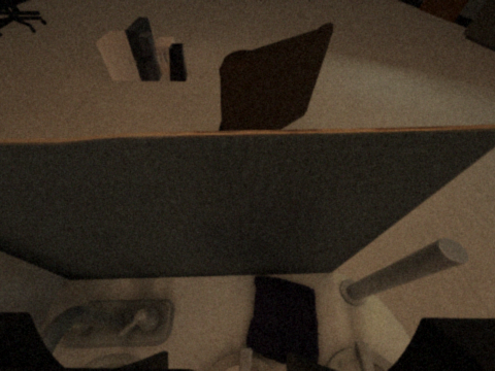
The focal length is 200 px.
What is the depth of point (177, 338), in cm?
31.1
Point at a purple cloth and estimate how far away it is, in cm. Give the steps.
Pixel: (289, 328)
Edge pixels: (251, 320), (317, 320)
Apparent size = 317 - 251 = 66 px
Actual size ≈ 10.4 cm
Depth = focal length * actual size / apparent size = 200 * 10.4 / 66 = 31.5 cm
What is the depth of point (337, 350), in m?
0.305
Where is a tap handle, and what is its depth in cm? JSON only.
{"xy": [151, 314], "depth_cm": 29.4}
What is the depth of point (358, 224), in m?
0.229
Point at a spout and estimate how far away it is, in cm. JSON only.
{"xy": [57, 327], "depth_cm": 19.1}
